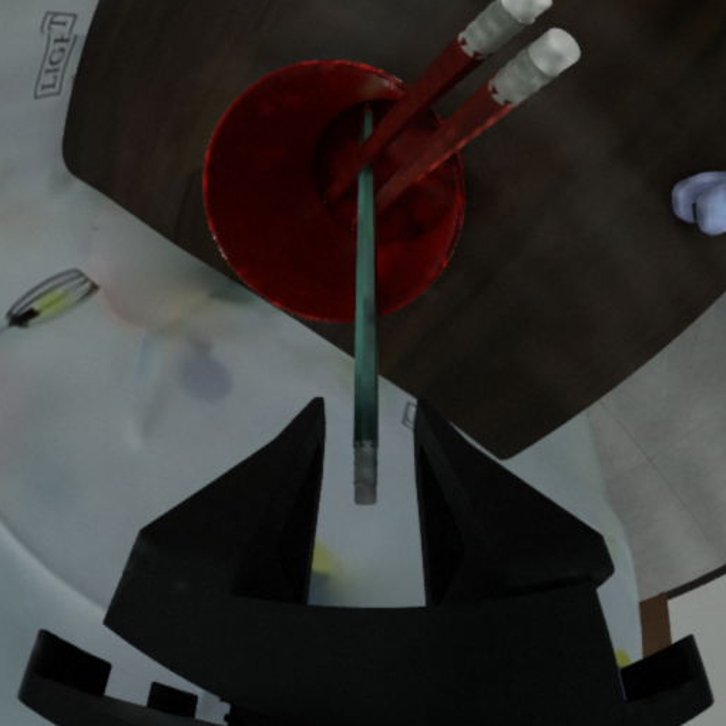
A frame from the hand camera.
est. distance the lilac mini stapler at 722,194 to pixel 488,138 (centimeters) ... 14.7
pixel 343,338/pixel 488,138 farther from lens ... pixel 343,338
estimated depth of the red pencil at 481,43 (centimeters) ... 5.0
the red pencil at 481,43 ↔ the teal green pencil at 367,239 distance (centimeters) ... 9.4
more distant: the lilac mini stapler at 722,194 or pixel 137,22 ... pixel 137,22
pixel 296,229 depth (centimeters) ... 18.9
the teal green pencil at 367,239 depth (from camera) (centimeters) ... 14.0
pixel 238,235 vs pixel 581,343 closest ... pixel 238,235
